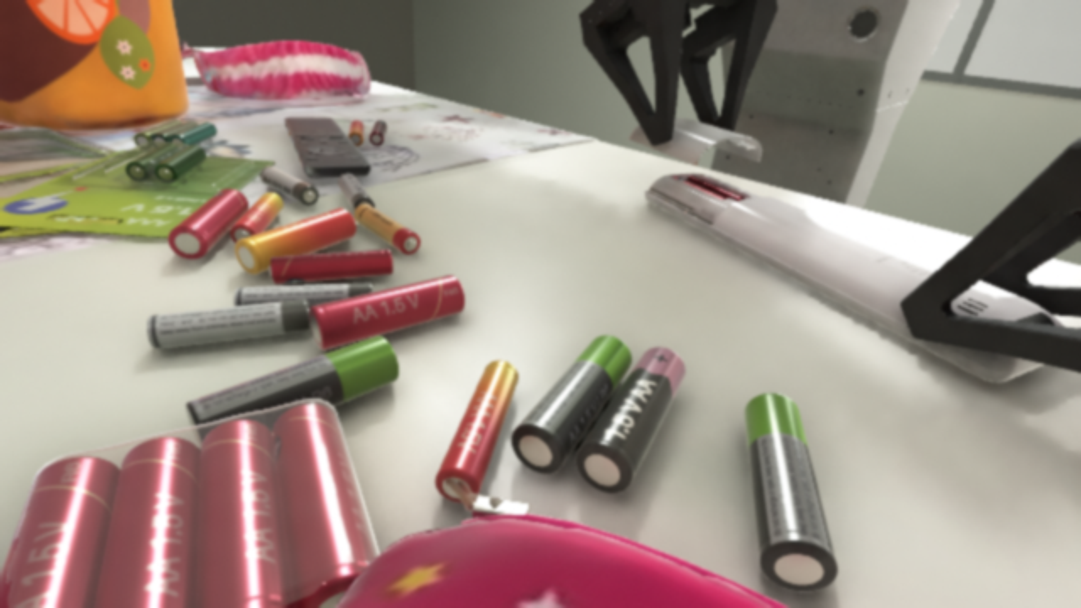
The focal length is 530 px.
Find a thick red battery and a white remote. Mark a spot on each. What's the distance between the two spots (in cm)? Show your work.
Thick red battery: pixel (335, 316), depth ≈ 15.9 cm
White remote: pixel (764, 237), depth ≈ 24.8 cm
Difference in the image plane ≈ 17.0 cm
Depth difference = 24.8 - 15.9 = 8.9 cm
Straight-line distance = sqrt(difference in the image plane^2 + depth difference^2) = sqrt(17.0^2 + 8.9^2) = 19.2 cm
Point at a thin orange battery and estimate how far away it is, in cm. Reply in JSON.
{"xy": [266, 213], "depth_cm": 23.6}
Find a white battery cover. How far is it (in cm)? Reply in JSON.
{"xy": [688, 151], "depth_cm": 28.1}
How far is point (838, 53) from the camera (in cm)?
56.6
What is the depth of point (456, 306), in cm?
18.2
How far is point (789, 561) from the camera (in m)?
0.102
